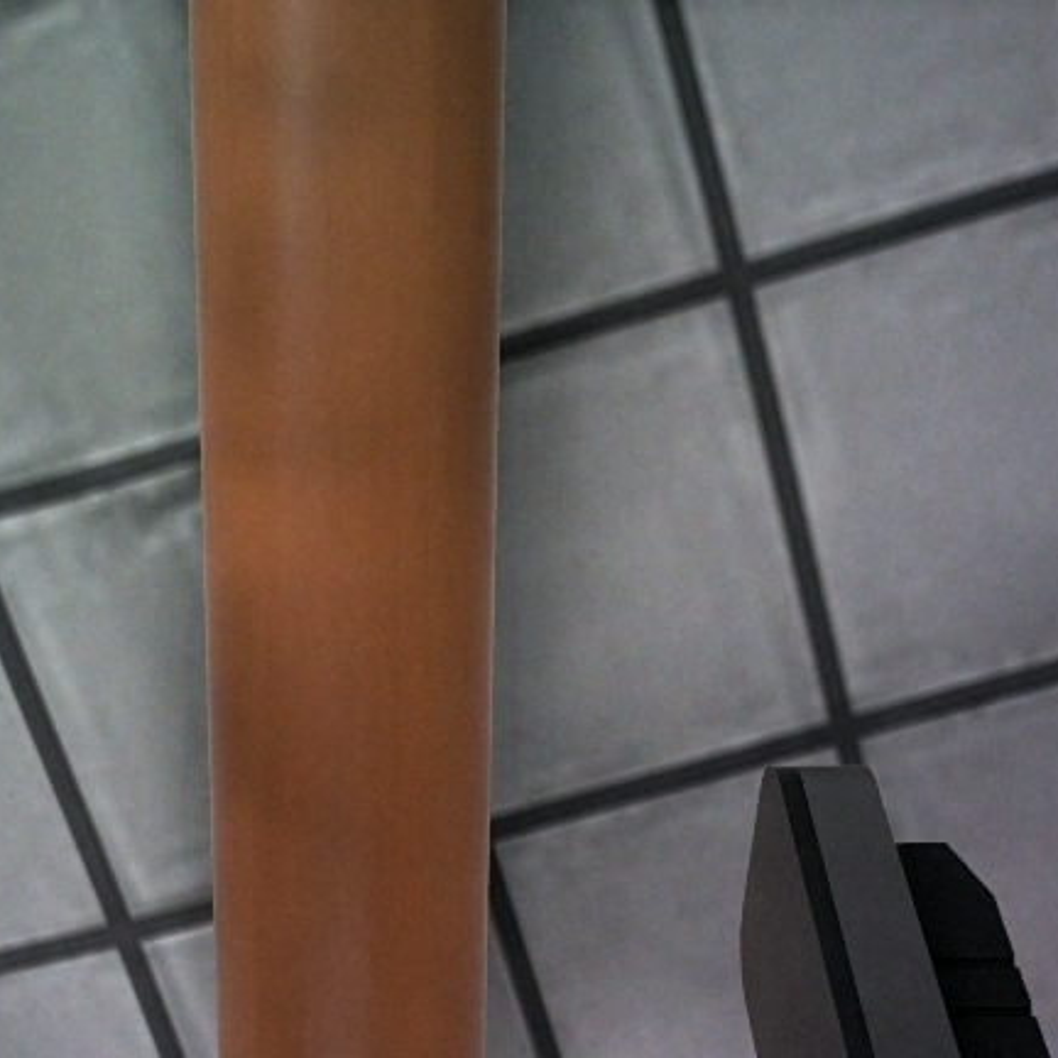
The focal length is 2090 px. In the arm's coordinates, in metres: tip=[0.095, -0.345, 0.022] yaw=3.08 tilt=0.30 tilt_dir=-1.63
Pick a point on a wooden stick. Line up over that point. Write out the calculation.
Wooden stick: at (383, 508)
Where the gripper would land: (332, 713)
Offset right in the picture ≈ 0.005 m
Offset up in the picture ≈ 0.018 m
Picture right, in the arm's axes = (cos(yaw), sin(yaw)) = (cos(3.08), sin(3.08)) = (-0.998, 0.062)
Picture up, in the arm's axes = (-sin(yaw), cos(yaw)) = (-0.062, -0.998)
Move = offset right * picture right + offset up * picture up = 0.005 * (-0.998, 0.062) + 0.018 * (-0.062, -0.998) = (-0.006, -0.018) m
New position = tip + move = (0.095, -0.345) + (-0.006, -0.018) = (0.089, -0.363) m
Distance to move = sqrt((-0.006)^2 + (-0.018)^2) = 0.019 m
Already lined up (within 0.02 m)? 0.019 < 0.02, so yes
